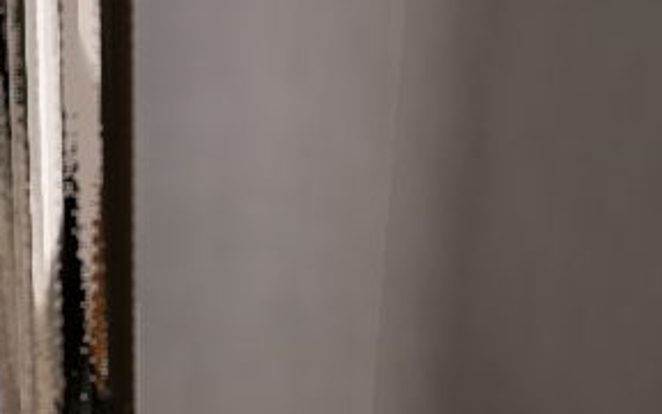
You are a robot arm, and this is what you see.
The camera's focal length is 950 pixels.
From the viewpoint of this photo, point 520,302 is 154 millimeters away.
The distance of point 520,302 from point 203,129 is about 73 millimeters.
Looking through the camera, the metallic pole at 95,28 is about 104 millimeters away.
